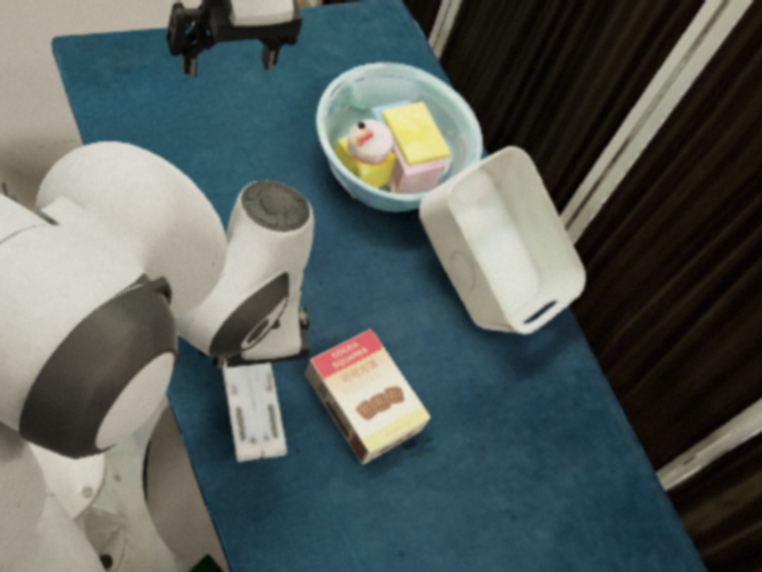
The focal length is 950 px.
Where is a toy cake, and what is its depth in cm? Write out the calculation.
Location: (367, 139)
Edges: (349, 131), (390, 152)
Span in the image = √((390 − 349)² + (152 − 131)²) = 46 px
Actual span ≈ 6.7 cm
Depth = focal length × actual span / span in the image = 950 × 6.7 / 46 = 138.4 cm
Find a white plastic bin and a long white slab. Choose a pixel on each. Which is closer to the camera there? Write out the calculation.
White plastic bin: pixel (497, 210), depth ≈ 144.5 cm
Long white slab: pixel (259, 434), depth ≈ 116.1 cm
Compare the depths: 116.1 < 144.5
Answer: long white slab
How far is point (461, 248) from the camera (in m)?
1.31
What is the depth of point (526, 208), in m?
1.42
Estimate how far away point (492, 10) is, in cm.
172.5
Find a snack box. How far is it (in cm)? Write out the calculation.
Location: (356, 367)
Edges: (336, 346), (398, 443)
Span in the image = √((398 − 336)² + (443 − 346)²) = 115 px
Actual span ≈ 15.5 cm
Depth = focal length × actual span / span in the image = 950 × 15.5 / 115 = 128.0 cm
